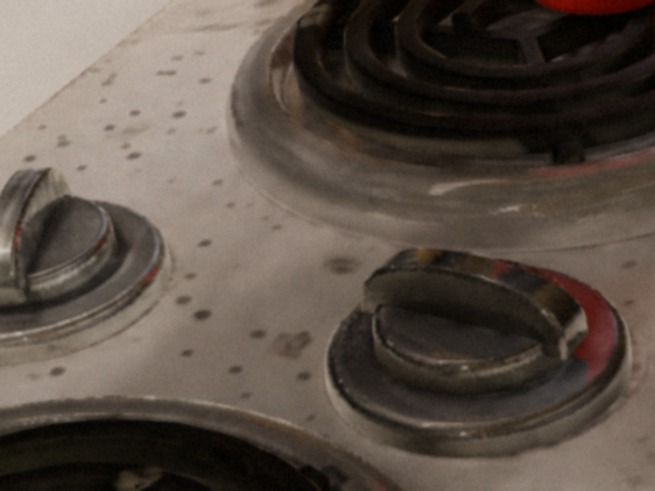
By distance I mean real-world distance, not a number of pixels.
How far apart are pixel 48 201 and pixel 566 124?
10.3 centimetres

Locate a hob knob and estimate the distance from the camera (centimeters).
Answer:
[521,326], 31.0 centimeters

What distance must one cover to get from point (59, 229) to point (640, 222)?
0.370ft

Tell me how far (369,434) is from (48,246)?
82 millimetres

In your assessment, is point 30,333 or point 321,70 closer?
point 30,333

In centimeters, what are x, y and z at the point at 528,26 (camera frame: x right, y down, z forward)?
(4.7, -5.1, 42.7)

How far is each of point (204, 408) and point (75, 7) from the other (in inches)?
66.64

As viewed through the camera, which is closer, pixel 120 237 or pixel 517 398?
pixel 517 398

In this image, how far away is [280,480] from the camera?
274mm

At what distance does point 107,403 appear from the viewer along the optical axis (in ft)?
1.01

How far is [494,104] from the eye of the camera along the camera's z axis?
0.37 m

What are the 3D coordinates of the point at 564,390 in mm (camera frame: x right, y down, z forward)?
(39, 24, 307)

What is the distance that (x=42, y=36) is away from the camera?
1.90 m

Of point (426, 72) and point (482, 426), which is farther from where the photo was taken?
point (426, 72)

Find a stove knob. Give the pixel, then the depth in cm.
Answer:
(29, 250), 35.1 cm

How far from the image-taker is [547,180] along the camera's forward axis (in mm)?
355

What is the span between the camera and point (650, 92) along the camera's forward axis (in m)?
0.37

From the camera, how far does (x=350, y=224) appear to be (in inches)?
14.50

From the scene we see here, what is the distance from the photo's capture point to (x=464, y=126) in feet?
1.20
